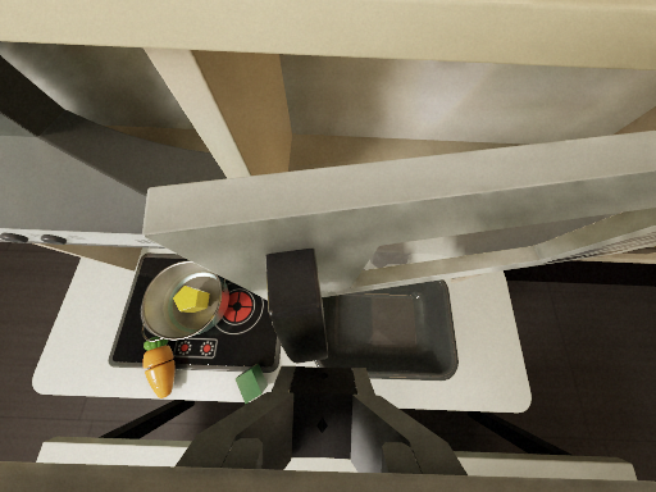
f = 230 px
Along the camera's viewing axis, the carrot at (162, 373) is 34.1 cm out.
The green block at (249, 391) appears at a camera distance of 33.2 cm.
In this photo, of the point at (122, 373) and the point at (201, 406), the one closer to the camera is the point at (122, 373).
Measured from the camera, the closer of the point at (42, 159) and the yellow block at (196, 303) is the point at (42, 159).
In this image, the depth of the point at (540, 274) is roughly 100.3 cm.
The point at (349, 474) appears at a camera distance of 3.2 cm.
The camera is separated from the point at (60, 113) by 13.4 cm.
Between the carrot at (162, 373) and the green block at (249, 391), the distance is 13.4 cm.
